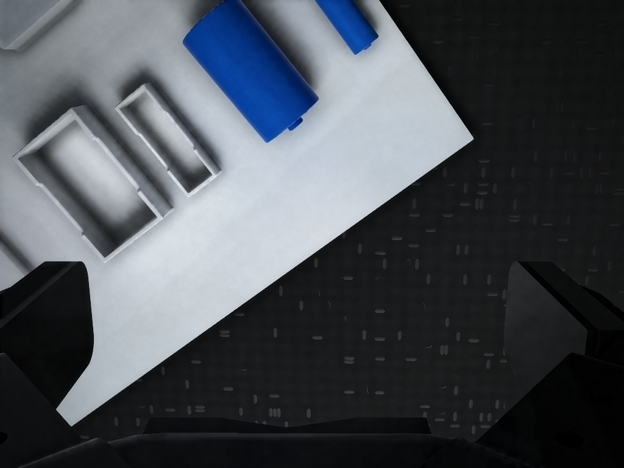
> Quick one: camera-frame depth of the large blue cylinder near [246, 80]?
28.0 cm
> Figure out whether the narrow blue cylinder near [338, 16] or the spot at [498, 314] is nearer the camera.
the narrow blue cylinder near [338, 16]
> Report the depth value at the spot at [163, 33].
30.6 cm
